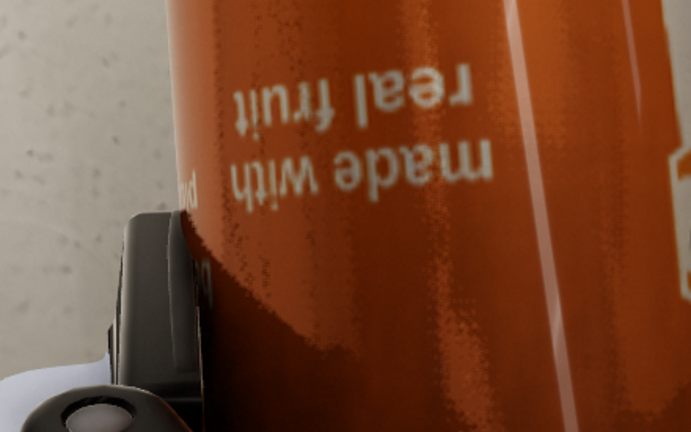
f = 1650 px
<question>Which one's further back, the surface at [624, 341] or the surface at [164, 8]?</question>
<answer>I'd go with the surface at [164, 8].</answer>
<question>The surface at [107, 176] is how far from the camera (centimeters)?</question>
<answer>Roughly 36.9 centimetres from the viewpoint.</answer>
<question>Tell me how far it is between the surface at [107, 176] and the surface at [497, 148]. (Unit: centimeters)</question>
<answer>Around 24.8 centimetres.</answer>
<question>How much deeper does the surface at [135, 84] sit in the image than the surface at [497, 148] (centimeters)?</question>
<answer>Something like 23.4 centimetres.</answer>
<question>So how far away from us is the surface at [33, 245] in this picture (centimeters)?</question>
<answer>That's 37.3 centimetres.</answer>
